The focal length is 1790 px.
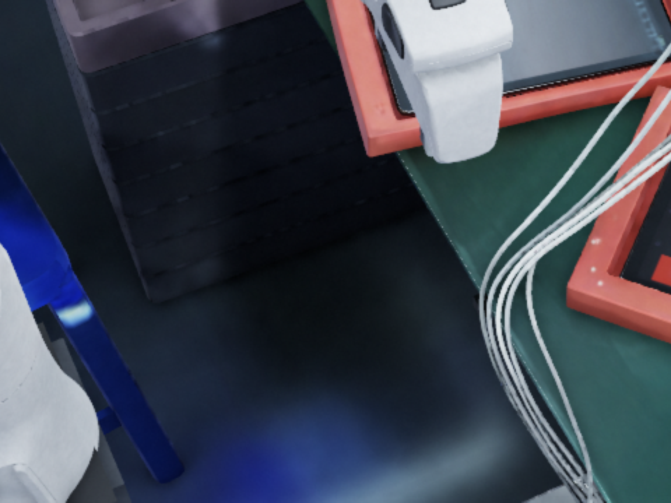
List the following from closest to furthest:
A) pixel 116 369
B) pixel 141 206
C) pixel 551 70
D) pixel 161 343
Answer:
pixel 551 70 → pixel 116 369 → pixel 141 206 → pixel 161 343

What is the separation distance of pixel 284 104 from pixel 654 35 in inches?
25.38

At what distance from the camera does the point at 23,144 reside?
95.82 inches

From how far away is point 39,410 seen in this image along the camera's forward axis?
1240 mm

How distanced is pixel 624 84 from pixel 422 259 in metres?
0.850

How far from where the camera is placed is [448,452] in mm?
2128

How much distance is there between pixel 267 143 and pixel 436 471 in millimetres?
437

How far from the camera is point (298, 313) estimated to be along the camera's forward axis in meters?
2.251

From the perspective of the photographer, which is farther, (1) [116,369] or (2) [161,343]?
(2) [161,343]

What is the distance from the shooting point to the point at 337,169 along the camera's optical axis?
7.169 ft

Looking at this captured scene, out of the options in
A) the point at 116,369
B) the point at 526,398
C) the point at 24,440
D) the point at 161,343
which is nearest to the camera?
the point at 24,440

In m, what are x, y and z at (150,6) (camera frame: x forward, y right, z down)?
(1.850, -0.192, -0.255)

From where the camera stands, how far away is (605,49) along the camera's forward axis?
1486 millimetres

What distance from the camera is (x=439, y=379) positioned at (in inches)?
85.99

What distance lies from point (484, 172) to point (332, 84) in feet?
2.069

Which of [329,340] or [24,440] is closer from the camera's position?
[24,440]

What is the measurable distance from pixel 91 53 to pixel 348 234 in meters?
0.549

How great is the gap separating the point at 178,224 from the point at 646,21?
810mm

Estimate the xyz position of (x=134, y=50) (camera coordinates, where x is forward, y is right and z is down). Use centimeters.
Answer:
(188.5, -21.2, -21.2)

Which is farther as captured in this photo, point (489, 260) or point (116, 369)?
point (116, 369)

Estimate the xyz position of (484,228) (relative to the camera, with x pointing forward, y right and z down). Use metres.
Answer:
(1.416, 0.118, -0.018)

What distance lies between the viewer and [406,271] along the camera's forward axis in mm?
2274

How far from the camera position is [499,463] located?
6.940 ft
